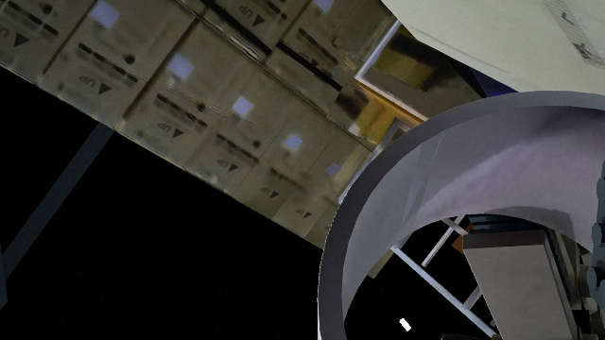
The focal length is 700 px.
Along where the gripper points, the separation between its tips and pixel [581, 121] is 36 mm.
The Euclidean distance from the gripper fingertips to the pale empty tape ring @ [523, 160] is 71 mm.
Pixel [568, 169] sits 79 mm from the gripper's fingertips.
The forward offset of pixel [573, 139] from the gripper's fingertips along the gripper's axis is 41 mm.
Getting the TCP in line with pixel [581, 121] takes 56 mm right and 5 mm up.
To line the gripper up with pixel [573, 139], it needs to move 57 mm right.
